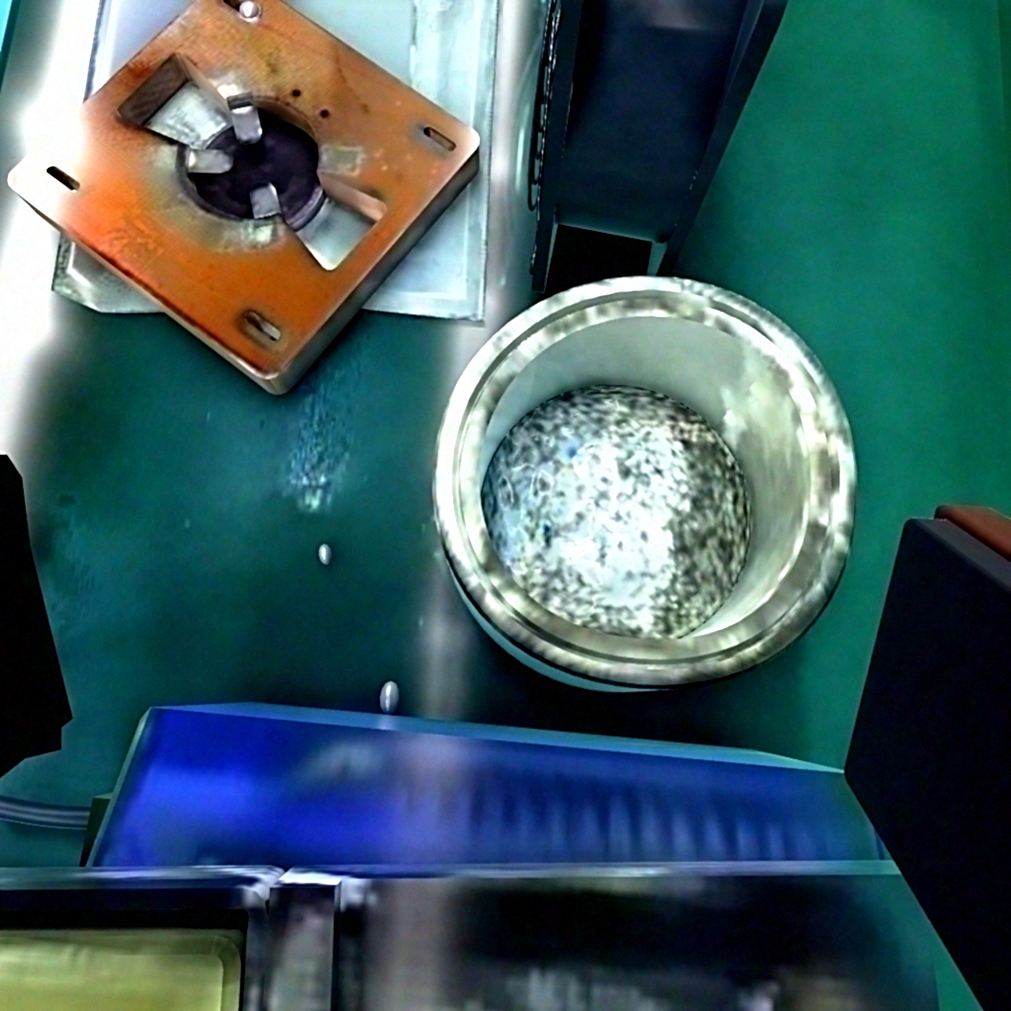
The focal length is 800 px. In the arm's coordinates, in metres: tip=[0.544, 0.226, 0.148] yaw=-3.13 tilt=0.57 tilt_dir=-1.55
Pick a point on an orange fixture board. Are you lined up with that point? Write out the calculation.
Orange fixture board: at (154, 173)
Spot straight below the gripper: (481, 670)
Gap right in the picture ≈ -0.109 m
Gap up in the picture ≈ 0.143 m
Picture right, in the arm's axes = (cos(yaw), sin(yaw)) = (cos(-3.13), sin(-3.13)) = (-1.000, -0.012)
Picture up, in the arm's axes = (-sin(yaw), cos(yaw)) = (0.012, -1.000)
Move = gap right × picture right + gap up × picture up = -0.109 × (-1.000, -0.012) + 0.143 × (0.012, -1.000) = (0.111, -0.142) m
Goal = tip + move = (0.544, 0.226) + (0.111, -0.142) = (0.655, 0.084) m
Distance to move = √(0.111² + (-0.142)²) = 0.180 m
Lined up (within 0.02 m)? 0.180 ≥ 0.02, so no
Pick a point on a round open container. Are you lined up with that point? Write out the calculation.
Round open container: at (691, 462)
Spot straight below the gripper: (481, 670)
Gap right in the picture ≈ 0.058 m
Gap up in the picture ≈ 0.063 m
Picture right, in the arm's axes = (cos(yaw), sin(yaw)) = (cos(-3.13), sin(-3.13)) = (-1.000, -0.012)
Picture up, in the arm's axes = (-sin(yaw), cos(yaw)) = (0.012, -1.000)
Move = gap right × picture right + gap up × picture up = 0.058 × (-1.000, -0.012) + 0.063 × (0.012, -1.000) = (-0.057, -0.064) m
Goal = tip + move = (0.544, 0.226) + (-0.057, -0.064) = (0.487, 0.162) m
Distance to move = √((-0.057)² + (-0.064)²) = 0.086 m
Lined up (within 0.02 m)? 0.086 ≥ 0.02, so no
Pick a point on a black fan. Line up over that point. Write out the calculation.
Black fan: at (621, 166)
Spot straight below the gripper: (481, 670)
Gap right in the picture ≈ 0.026 m
Gap up in the picture ≈ 0.116 m
Picture right, in the arm's axes = (cos(yaw), sin(yaw)) = (cos(-3.13), sin(-3.13)) = (-1.000, -0.012)
Picture up, in the arm's axes = (-sin(yaw), cos(yaw)) = (0.012, -1.000)
Move = gap right × picture right + gap up × picture up = 0.026 × (-1.000, -0.012) + 0.116 × (0.012, -1.000) = (-0.025, -0.116) m
Goal = tip + move = (0.544, 0.226) + (-0.025, -0.116) = (0.519, 0.110) m
Distance to move = √((-0.025)² + (-0.116)²) = 0.119 m
Lined up to begin with (within 0.02 m)? 0.119 ≥ 0.02, so no
